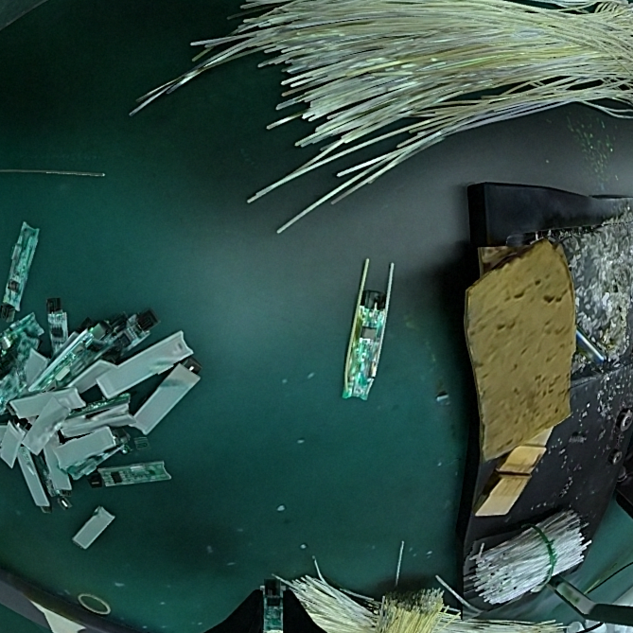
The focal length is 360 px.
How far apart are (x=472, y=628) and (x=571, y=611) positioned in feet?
0.548

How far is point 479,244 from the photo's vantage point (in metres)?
0.105

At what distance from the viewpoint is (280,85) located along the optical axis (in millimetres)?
95

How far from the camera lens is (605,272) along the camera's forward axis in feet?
0.362

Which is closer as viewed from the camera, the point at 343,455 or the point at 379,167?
the point at 379,167

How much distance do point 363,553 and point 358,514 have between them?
1.10 inches

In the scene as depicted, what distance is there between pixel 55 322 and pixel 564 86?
20.6 cm

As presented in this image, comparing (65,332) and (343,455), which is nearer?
(65,332)

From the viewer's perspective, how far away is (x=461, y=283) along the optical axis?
114 mm

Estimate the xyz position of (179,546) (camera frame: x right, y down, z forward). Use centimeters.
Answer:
(-6.0, 10.2, 13.0)

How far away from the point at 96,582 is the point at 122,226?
18.9 cm

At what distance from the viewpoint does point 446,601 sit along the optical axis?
157 mm

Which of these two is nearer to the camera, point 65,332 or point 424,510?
point 65,332

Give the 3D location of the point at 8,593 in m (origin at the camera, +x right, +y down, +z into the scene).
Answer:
(-0.200, 0.179, 0.121)

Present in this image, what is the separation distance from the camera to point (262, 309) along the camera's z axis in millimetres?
110

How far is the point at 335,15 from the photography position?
84 mm

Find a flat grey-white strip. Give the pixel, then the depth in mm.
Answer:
(76, 450), 105 mm

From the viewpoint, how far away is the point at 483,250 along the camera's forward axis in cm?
9.5
